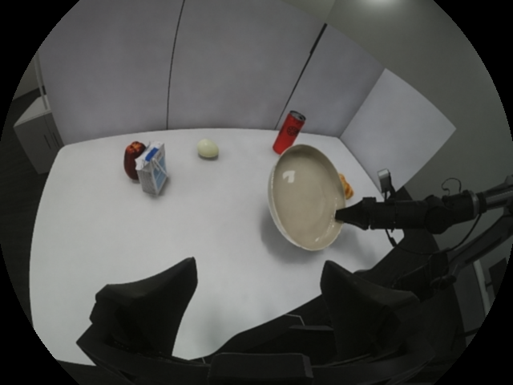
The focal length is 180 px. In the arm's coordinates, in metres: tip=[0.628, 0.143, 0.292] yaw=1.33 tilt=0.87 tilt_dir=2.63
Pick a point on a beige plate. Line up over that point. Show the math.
Beige plate: pixel (299, 169)
Spot straight below the gripper: (220, 296)
Offset right in the image ≈ 0.113 m
Offset up in the image ≈ 0.236 m
Image right, in the arm's axes = (cos(yaw), sin(yaw)) = (cos(1.33), sin(1.33)) = (0.238, 0.971)
Image up, in the arm's axes = (-sin(yaw), cos(yaw)) = (-0.971, 0.238)
Move = offset right · image right + offset up · image up = 0.113 · (0.238, 0.971) + 0.236 · (-0.971, 0.238) = (-0.202, 0.166) m
Goal = tip + move = (0.628, 0.143) + (-0.202, 0.166) = (0.426, 0.309) m
Length of the move = √((-0.202)² + 0.166²) = 0.261 m
Lined up before moving (within 0.02 m)? 0.261 ≥ 0.02, so no
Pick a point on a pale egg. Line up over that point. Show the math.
Pale egg: pixel (206, 146)
Spot straight below the gripper: (220, 296)
Offset right in the image ≈ -0.092 m
Offset up in the image ≈ 0.338 m
Image right, in the arm's axes = (cos(yaw), sin(yaw)) = (cos(1.33), sin(1.33)) = (0.238, 0.971)
Image up, in the arm's axes = (-sin(yaw), cos(yaw)) = (-0.971, 0.238)
Move = offset right · image right + offset up · image up = -0.092 · (0.238, 0.971) + 0.338 · (-0.971, 0.238) = (-0.350, -0.009) m
Goal = tip + move = (0.628, 0.143) + (-0.350, -0.009) = (0.278, 0.134) m
Length of the move = √((-0.350)² + (-0.009)²) = 0.350 m
Lined up before moving (within 0.02 m)? 0.350 ≥ 0.02, so no
